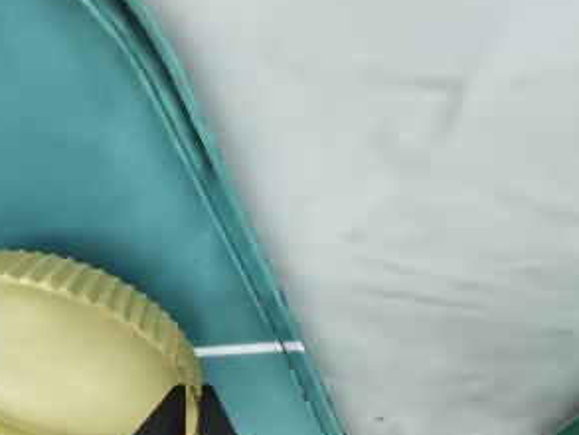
(1) How far off is the spot at (408, 354) from whoever took this picture?
A) 13.2 cm
B) 7.3 cm
Solution: A
(2) Work out how far the spot at (289, 129) is from the camera's viewpoint.
A) 2.7 cm
B) 9.7 cm
C) 6.3 cm
D) 4.1 cm
Solution: B
(3) Depth to the spot at (218, 386), please.
A) 13.0 cm
B) 21.8 cm
Solution: A
(4) Find the depth of the spot at (64, 4).
A) 4.4 cm
B) 8.0 cm
C) 26.5 cm
D) 14.6 cm
Solution: B
(5) distance from camera to the spot at (342, 408)?
A) 8.3 cm
B) 4.8 cm
C) 2.8 cm
D) 14.3 cm
Solution: D
(6) Say the depth of the spot at (174, 345).
A) 12.8 cm
B) 19.2 cm
C) 8.5 cm
Solution: C
